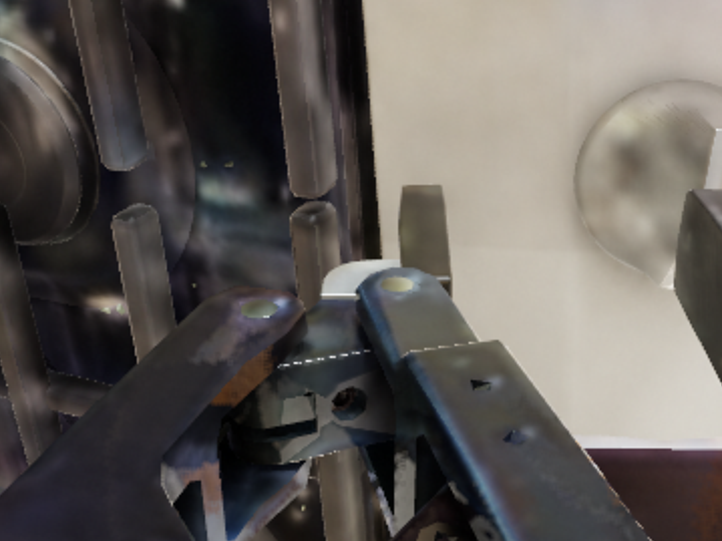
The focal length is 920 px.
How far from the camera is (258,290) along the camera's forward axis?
123 millimetres

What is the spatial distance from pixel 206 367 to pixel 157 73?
20.2 cm

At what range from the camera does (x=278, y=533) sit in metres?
0.367

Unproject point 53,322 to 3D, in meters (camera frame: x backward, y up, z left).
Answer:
(-0.370, -0.020, 0.121)

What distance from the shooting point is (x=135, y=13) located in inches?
11.18

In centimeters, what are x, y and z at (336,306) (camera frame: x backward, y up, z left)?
(-13.1, -0.5, 0.3)

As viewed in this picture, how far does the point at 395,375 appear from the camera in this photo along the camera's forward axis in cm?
10.7

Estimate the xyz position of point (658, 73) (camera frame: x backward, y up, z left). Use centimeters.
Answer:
(-19.9, 4.4, -6.6)

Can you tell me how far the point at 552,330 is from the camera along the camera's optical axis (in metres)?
0.232

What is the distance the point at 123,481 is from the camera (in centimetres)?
9.0

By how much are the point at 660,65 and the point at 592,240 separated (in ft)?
0.146

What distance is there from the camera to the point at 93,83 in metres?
0.244

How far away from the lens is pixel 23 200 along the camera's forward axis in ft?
1.020

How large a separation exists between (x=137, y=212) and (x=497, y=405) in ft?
0.626

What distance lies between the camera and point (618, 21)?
0.638 ft

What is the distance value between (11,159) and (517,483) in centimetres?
26.4
